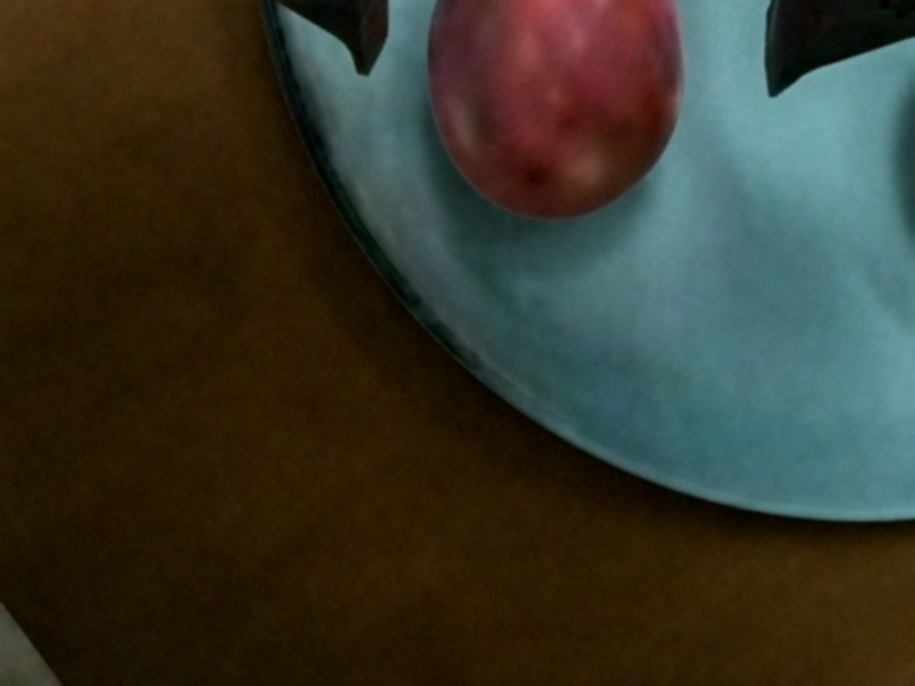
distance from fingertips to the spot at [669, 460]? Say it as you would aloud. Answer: Nine centimetres
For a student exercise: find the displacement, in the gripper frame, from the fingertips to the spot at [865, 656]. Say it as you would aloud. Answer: Eight centimetres right, then thirteen centimetres down, then three centimetres forward
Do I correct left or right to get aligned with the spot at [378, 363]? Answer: Left
